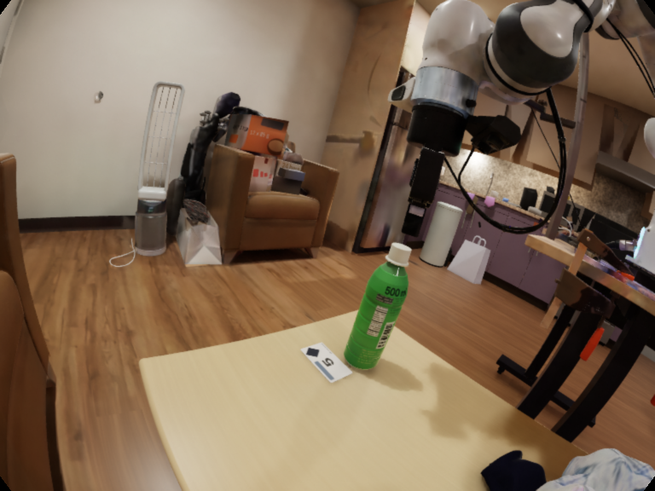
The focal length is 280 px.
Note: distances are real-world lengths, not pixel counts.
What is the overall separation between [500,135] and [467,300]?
203.7cm

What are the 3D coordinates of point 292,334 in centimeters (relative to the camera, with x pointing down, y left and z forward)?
(15.9, 6.2, 47.4)

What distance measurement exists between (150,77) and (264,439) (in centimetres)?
207.4

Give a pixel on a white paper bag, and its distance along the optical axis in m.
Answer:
(207,242), 1.524 m

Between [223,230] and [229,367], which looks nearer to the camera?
[229,367]

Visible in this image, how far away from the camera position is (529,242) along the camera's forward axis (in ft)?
1.56

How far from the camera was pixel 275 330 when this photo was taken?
115.5cm

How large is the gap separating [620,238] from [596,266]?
513 mm

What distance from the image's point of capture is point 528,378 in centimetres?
98.3

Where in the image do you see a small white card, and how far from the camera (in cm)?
(326, 362), 42.0 cm

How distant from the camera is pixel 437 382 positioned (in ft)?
1.38

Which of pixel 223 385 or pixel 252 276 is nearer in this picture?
pixel 223 385

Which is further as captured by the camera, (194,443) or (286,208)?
(286,208)

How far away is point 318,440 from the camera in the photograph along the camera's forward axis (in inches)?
10.98

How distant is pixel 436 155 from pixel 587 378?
207.2 centimetres

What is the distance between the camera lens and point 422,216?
0.30 metres

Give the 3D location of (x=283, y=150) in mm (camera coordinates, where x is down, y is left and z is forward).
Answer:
(-733, 338, 2024)

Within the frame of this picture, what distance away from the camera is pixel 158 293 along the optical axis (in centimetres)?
113.4

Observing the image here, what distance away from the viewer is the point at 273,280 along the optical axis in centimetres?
158.1

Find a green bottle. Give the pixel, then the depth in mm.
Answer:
(378,325), 389 mm
